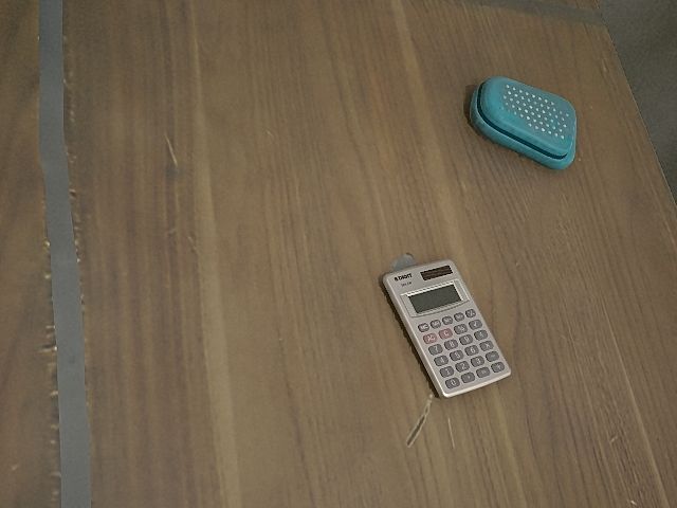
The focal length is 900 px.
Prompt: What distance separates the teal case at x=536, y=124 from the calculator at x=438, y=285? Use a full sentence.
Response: As the crow flies, the teal case at x=536, y=124 to the calculator at x=438, y=285 is 17.1 centimeters.

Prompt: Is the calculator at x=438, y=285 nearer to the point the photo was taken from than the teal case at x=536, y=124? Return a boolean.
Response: True

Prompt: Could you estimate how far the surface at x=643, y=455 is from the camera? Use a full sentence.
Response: The surface at x=643, y=455 is at a depth of 58.0 centimeters.

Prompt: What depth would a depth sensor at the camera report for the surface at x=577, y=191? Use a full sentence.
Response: From the lens, the surface at x=577, y=191 is about 68.6 centimeters away.

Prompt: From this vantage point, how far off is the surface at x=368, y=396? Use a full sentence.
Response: The photo places the surface at x=368, y=396 at a depth of 52.4 centimeters.

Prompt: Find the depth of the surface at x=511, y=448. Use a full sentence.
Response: The range from the camera to the surface at x=511, y=448 is 54.4 centimeters.

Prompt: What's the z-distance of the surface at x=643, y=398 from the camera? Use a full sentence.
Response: Relative to the camera, the surface at x=643, y=398 sits at a depth of 60.5 centimeters.

